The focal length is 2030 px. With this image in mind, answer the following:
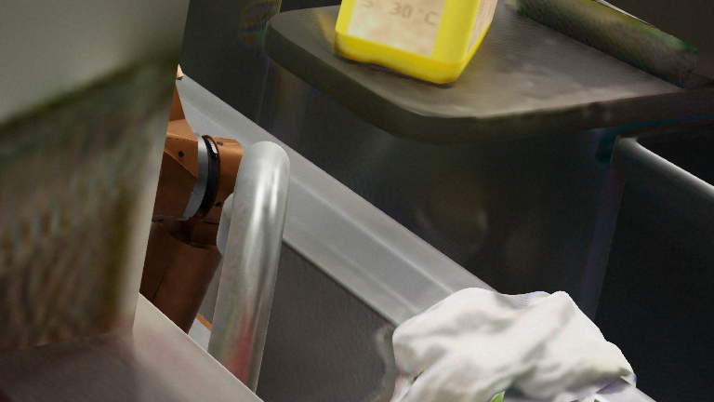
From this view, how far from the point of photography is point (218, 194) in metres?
1.073

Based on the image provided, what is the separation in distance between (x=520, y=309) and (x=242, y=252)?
1.892 feet

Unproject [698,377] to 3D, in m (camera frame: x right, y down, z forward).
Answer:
(0.334, 0.172, 1.983)

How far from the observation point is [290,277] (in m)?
1.310

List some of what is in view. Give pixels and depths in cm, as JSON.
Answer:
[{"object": "metal tap", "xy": [259, 173], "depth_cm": 68.1}]

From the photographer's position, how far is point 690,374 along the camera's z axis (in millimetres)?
1991

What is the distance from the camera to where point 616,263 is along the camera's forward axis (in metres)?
2.044

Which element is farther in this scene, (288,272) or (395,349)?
(288,272)

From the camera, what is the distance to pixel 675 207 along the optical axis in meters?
1.973

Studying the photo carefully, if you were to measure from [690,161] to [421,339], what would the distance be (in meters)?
0.944

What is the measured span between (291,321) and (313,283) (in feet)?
0.122

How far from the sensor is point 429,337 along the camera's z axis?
120.7 centimetres

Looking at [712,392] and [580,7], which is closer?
[712,392]

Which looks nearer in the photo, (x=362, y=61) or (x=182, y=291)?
(x=182, y=291)

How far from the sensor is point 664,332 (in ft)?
6.591

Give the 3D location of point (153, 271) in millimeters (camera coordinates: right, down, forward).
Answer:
(-111, 38, 1105)

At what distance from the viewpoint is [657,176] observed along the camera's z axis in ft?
6.436

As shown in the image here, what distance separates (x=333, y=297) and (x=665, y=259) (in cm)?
78.2
